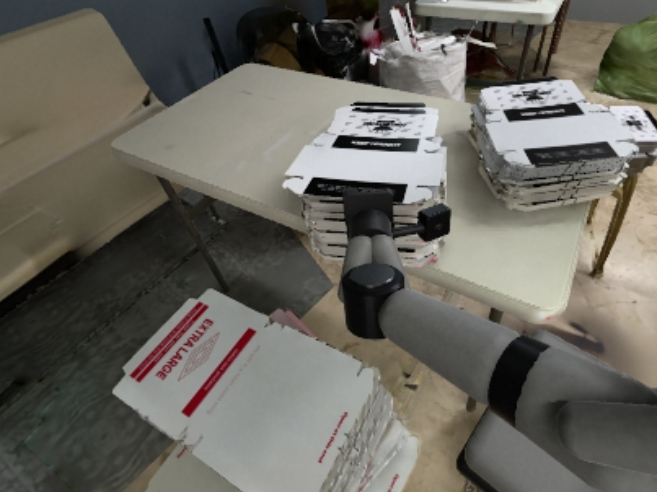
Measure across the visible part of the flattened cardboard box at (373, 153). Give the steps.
Actual span ~ 26.2 cm
Edges: (303, 147), (443, 159)
Span in the image = sqrt((443 - 303)**2 + (159 - 147)**2) = 141 px
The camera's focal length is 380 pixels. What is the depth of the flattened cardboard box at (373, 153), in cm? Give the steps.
Distance from the camera = focal length * actual span / span in the image = 380 * 26.2 / 141 = 70.6 cm
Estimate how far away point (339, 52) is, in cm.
217.8
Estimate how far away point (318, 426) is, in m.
0.909
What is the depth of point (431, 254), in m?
0.686
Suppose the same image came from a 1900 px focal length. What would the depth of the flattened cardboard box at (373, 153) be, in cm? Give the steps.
Distance from the camera = focal length * actual span / span in the image = 1900 * 26.2 / 141 = 353.0 cm
